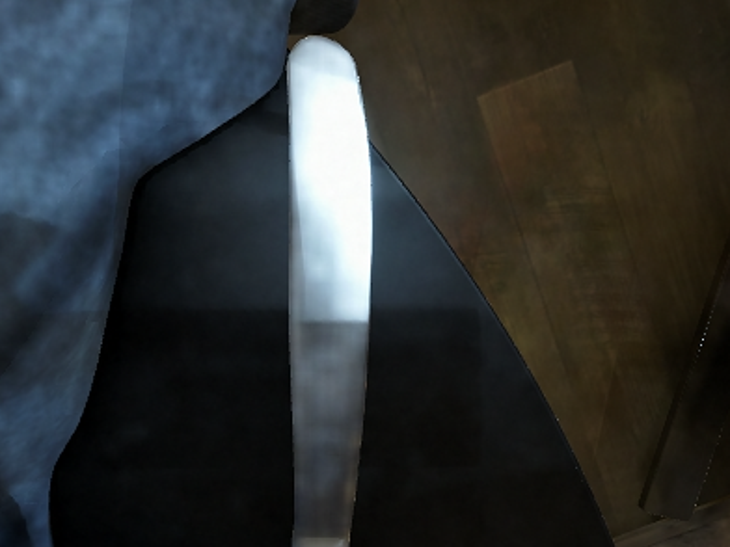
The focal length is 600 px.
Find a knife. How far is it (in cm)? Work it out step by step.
Position in the image: (323, 320)
Opposite edges: (290, 365), (366, 365)
Apparent size = 366 - 290 = 76 px
True size ~ 1.6 cm
Distance from the camera = focal length * true size / apparent size = 600 * 1.6 / 76 = 12.6 cm
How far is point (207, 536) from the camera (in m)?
0.201
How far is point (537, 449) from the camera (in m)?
0.197
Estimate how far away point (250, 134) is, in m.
0.181
